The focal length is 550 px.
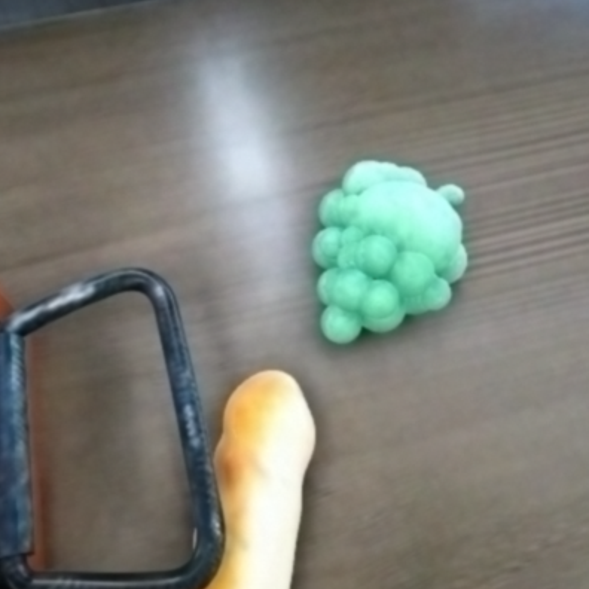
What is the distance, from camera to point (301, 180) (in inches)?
10.00

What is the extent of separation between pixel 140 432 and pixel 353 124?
6.87 inches

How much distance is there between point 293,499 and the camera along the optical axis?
6.74 inches

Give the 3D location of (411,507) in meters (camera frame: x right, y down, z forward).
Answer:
(0.039, 0.072, 0.192)

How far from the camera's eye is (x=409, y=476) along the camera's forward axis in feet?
0.65

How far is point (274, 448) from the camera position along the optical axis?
0.17 metres

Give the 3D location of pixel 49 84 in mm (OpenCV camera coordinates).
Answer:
(-128, -110, 276)

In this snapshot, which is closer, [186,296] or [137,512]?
[137,512]

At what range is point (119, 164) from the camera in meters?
0.25

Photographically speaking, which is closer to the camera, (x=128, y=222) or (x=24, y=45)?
(x=128, y=222)

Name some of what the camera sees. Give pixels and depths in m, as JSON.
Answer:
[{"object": "green toy grapes", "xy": [391, 213], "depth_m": 0.201}]

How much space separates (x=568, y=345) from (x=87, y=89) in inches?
9.96

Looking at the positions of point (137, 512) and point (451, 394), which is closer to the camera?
point (137, 512)

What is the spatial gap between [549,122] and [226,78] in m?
0.16

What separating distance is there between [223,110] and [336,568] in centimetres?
20.8

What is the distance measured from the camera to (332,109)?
0.904 ft

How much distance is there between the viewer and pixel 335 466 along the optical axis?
197mm

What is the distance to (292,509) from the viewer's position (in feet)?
0.56
